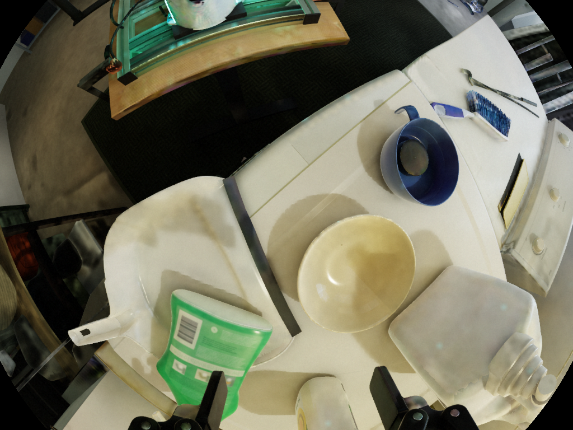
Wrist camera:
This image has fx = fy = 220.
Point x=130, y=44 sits 13.1 inches from the camera.
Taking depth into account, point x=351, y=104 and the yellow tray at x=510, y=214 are 22.5 inches apart.
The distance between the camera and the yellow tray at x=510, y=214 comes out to 15.4 inches.
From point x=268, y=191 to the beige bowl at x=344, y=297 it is 6.6 inches.
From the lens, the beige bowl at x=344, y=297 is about 10.6 inches away.
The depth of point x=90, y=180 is 45.9 inches.
